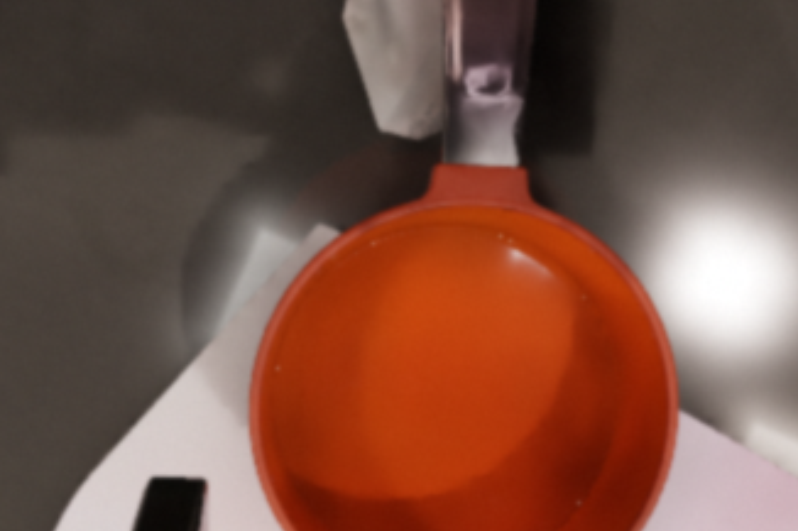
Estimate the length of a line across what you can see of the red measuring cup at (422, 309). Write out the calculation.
Physical size ≈ 6.3 cm
Opposite edges: (252, 367), (609, 247)
Size in the image = √((609 - 252)² + (367 - 247)²) = 377 px
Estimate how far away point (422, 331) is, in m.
0.26
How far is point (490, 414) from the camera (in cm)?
26.5
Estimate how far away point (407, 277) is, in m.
0.26
